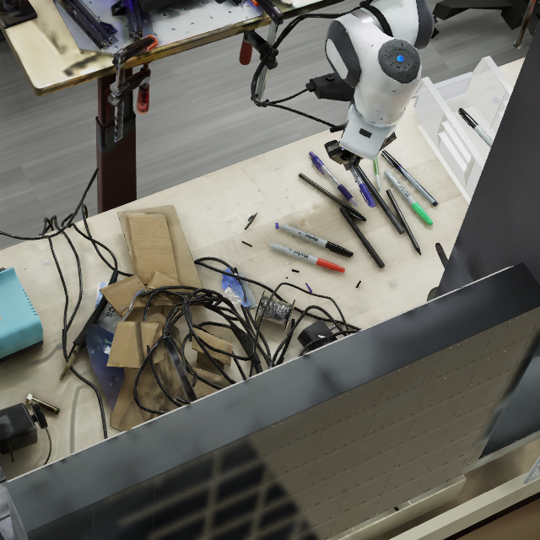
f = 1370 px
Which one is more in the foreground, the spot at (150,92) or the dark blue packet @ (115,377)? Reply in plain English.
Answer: Going with the dark blue packet @ (115,377).
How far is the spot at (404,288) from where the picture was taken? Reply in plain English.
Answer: I'd estimate 235 centimetres.
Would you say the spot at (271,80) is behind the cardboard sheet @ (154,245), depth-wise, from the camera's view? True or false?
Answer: true
